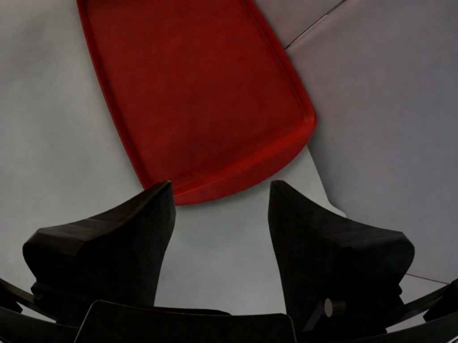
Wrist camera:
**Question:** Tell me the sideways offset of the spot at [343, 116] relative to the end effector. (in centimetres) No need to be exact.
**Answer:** Lining my fingers up with the spot at [343, 116] takes a sideways move of 16 centimeters to the right.

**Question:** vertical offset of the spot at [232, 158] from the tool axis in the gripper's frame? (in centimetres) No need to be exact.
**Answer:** The TCP, moving up or down in the tool frame to center on the spot at [232, 158], needs to go 4 centimeters down.

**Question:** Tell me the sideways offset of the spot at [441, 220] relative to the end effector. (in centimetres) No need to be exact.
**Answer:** Lining my fingers up with the spot at [441, 220] takes a sideways move of 26 centimeters to the right.

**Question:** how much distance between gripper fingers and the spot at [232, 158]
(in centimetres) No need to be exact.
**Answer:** Distance from the claw tips to the spot at [232, 158] is estimated at 16 centimeters.

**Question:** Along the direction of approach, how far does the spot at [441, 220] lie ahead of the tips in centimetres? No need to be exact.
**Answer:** The gripper's remaining advance to be level with the spot at [441, 220] is 4 centimeters.

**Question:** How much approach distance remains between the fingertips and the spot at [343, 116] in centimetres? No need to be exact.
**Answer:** Moving straight along its axis, the tool tip reaches the level of the spot at [343, 116] after 18 centimeters.

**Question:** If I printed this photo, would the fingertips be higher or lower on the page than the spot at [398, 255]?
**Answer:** In the photo, the fingertips appear higher than the spot at [398, 255].

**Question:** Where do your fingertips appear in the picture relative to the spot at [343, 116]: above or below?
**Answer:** In the picture, the fingertips are below the spot at [343, 116].

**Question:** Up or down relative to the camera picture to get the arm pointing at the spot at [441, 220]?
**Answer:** In the wrist camera frame, the gripper points at the spot at [441, 220] by going down.

